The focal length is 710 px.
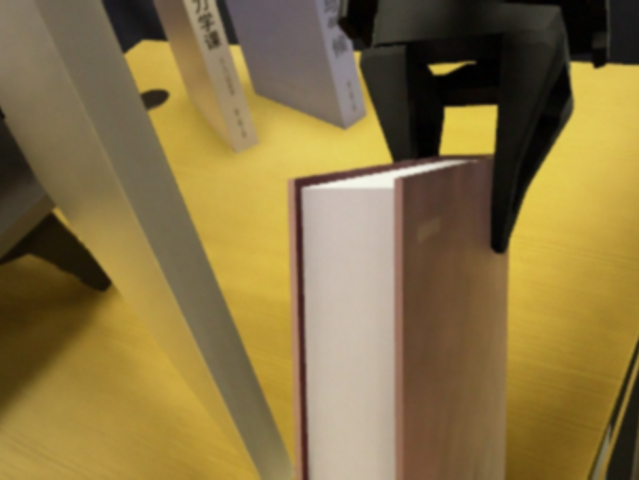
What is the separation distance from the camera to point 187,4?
2.227 ft

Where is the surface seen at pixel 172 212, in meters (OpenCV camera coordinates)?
(-0.045, -0.008, 0.217)

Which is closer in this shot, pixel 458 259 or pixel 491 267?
pixel 458 259

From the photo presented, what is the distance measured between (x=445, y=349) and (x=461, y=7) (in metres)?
0.137

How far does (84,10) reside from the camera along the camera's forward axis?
0.175 m

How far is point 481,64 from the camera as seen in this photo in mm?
315

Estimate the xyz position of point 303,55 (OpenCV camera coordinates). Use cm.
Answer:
(-1.7, -19.5, 75.5)

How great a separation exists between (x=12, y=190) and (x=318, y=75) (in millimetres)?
339

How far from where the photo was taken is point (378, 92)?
0.283 metres

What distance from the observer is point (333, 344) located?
18.4 centimetres

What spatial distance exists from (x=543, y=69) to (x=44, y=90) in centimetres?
17.5

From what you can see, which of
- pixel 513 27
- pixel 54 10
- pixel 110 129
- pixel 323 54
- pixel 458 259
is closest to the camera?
pixel 54 10

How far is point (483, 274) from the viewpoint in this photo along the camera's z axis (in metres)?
0.264

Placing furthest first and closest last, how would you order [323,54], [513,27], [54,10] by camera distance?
[323,54]
[513,27]
[54,10]

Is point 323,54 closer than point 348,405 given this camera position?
No

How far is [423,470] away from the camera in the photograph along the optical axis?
0.195 meters

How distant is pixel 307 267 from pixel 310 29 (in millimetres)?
576

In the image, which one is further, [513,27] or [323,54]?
[323,54]

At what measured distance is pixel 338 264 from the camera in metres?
0.180

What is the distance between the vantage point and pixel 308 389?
188 mm

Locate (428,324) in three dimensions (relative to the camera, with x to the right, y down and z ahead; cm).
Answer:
(2.9, 2.3, 19.4)

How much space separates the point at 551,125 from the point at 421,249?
14.6 cm

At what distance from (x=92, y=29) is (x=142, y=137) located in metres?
0.033
